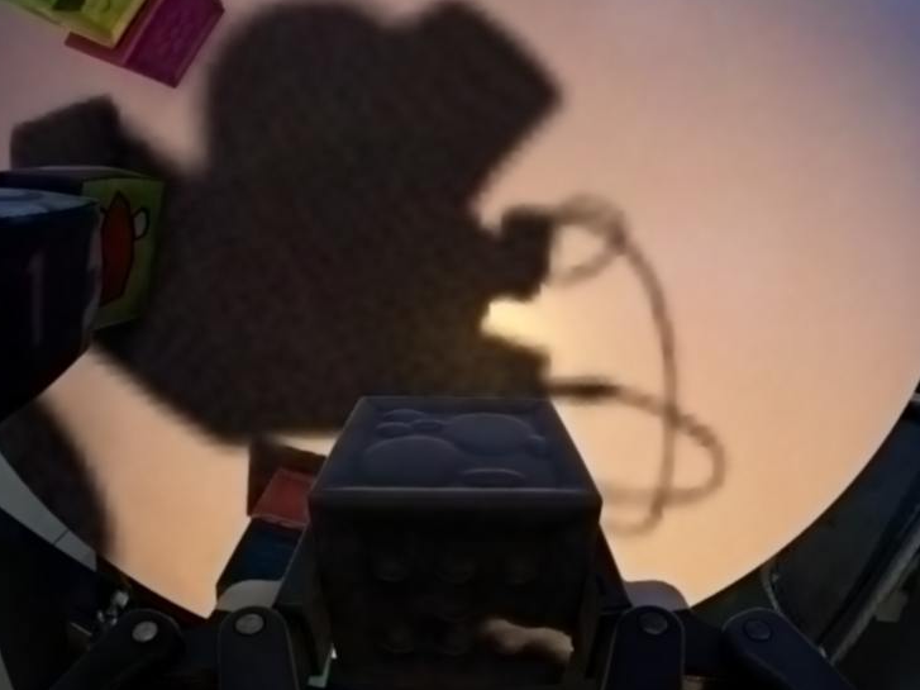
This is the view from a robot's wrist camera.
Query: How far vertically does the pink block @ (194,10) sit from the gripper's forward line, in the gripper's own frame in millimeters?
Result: Up: 206 millimeters
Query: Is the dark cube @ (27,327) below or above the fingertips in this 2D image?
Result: Above
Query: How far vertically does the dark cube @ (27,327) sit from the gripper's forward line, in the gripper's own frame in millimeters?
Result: Up: 55 millimeters
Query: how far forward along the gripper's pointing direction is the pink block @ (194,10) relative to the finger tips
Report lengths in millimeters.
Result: 123 millimeters
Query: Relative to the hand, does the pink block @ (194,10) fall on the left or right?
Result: Left
